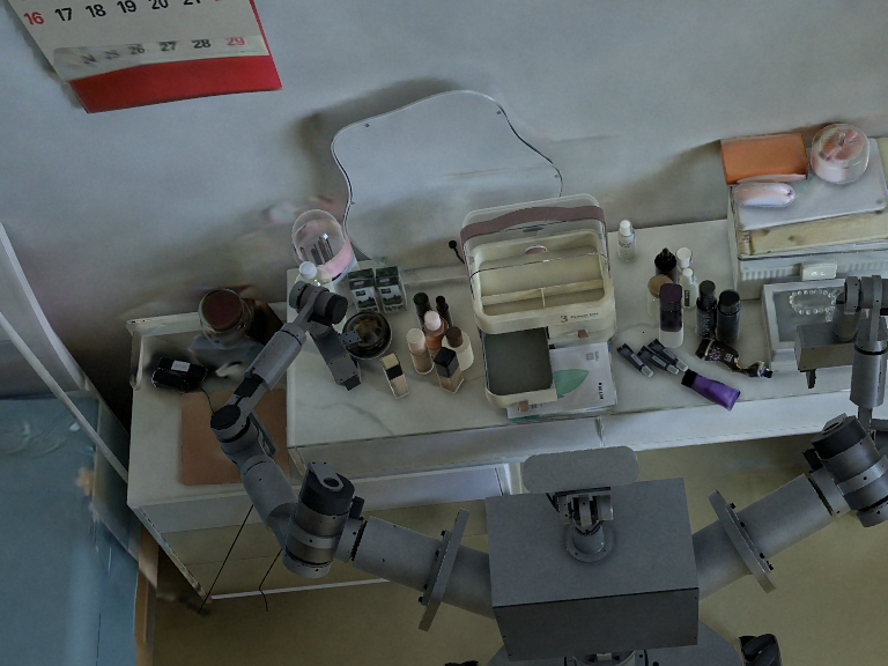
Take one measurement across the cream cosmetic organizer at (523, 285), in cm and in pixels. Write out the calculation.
Real span: about 25.9 cm
Opposite edges: (474, 314), (613, 293)
Span in pixels = sqrt((613 - 474)^2 + (314 - 293)^2) = 141 px
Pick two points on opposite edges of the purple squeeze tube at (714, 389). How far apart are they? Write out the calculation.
Real span: about 8.7 cm
Opposite edges: (693, 378), (735, 401)
Span in pixels = sqrt((735 - 693)^2 + (401 - 378)^2) = 48 px
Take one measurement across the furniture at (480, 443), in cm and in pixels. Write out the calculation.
Real span: about 57.2 cm
Opposite edges: (304, 461), (599, 431)
Span in pixels = sqrt((599 - 304)^2 + (461 - 431)^2) = 297 px
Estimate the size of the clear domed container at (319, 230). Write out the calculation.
Real span: about 10.3 cm
Opposite edges: (305, 212), (329, 261)
Span in pixels = sqrt((329 - 305)^2 + (261 - 212)^2) = 55 px
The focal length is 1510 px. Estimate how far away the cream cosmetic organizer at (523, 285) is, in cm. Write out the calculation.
Distance = focal length * real span / span in pixels = 1510 * 25.9 / 141 = 277.4 cm
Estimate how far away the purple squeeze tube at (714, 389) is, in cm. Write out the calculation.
Distance = focal length * real span / span in pixels = 1510 * 8.7 / 48 = 273.7 cm
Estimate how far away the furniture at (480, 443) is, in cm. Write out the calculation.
Distance = focal length * real span / span in pixels = 1510 * 57.2 / 297 = 290.8 cm
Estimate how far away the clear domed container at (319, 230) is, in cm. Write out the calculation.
Distance = focal length * real span / span in pixels = 1510 * 10.3 / 55 = 282.8 cm
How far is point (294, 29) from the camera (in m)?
2.48
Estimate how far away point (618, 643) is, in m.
2.27
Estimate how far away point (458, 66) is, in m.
2.58
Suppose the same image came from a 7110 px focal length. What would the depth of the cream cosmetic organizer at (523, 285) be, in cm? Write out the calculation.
Distance = focal length * real span / span in pixels = 7110 * 25.9 / 141 = 1306.0 cm
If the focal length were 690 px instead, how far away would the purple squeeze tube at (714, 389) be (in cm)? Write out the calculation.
Distance = focal length * real span / span in pixels = 690 * 8.7 / 48 = 125.1 cm
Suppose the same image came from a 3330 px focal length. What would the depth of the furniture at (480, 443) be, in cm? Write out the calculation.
Distance = focal length * real span / span in pixels = 3330 * 57.2 / 297 = 641.3 cm
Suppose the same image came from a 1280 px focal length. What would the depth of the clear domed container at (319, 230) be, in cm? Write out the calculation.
Distance = focal length * real span / span in pixels = 1280 * 10.3 / 55 = 239.7 cm
